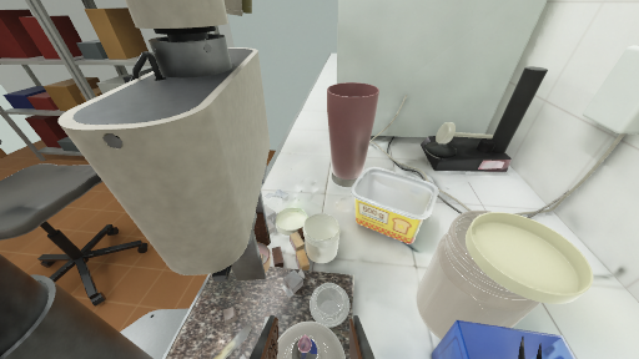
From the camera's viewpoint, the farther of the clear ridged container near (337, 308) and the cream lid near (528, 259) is the clear ridged container.
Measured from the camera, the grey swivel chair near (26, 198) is 1.023m away.
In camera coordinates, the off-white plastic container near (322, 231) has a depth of 0.396m.
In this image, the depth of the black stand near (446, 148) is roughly 0.571m.
